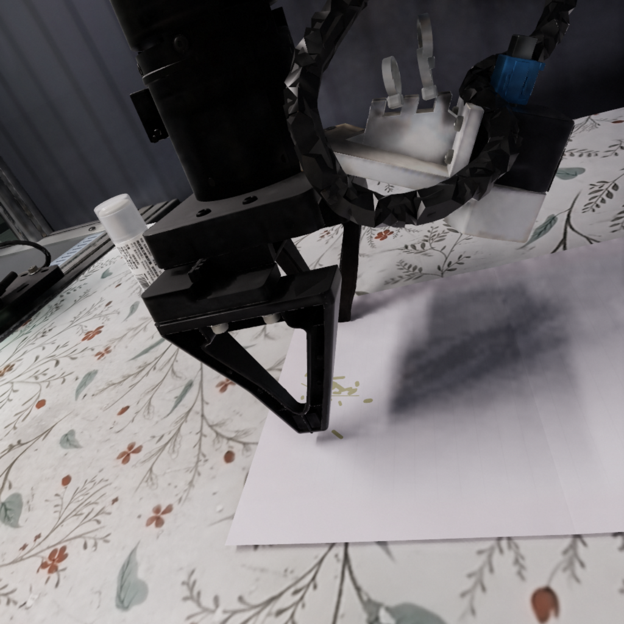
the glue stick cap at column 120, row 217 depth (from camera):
325 mm.
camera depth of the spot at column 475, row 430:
190 mm.
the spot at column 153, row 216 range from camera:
677 mm.
